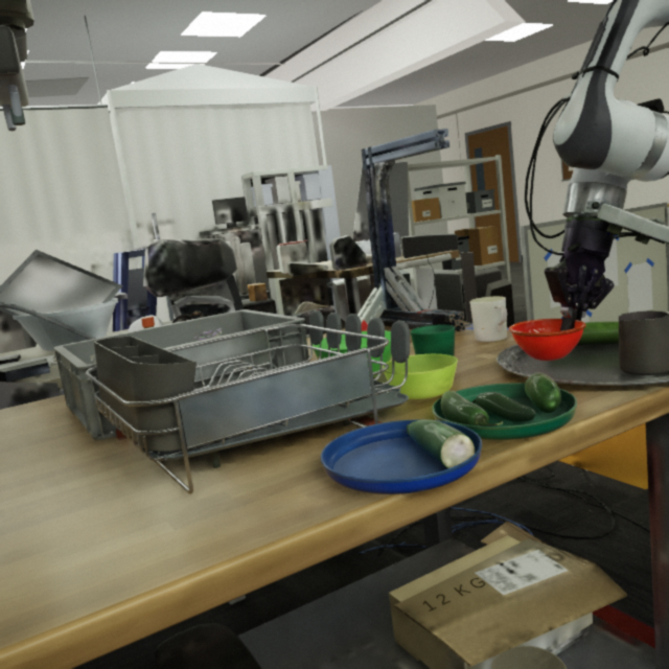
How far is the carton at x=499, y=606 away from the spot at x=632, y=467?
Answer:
Best guess: 5 ft.
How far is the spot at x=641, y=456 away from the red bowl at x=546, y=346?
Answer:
Best guess: 6 ft.
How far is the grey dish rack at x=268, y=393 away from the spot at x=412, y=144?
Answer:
Best guess: 3 ft.
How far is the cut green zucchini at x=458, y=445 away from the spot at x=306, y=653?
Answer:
Best guess: 3 ft.
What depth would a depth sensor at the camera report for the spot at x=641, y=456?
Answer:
8 ft.
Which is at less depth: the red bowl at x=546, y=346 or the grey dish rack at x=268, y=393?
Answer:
Looks like the grey dish rack.
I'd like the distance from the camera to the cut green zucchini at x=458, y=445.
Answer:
Around 2 ft.
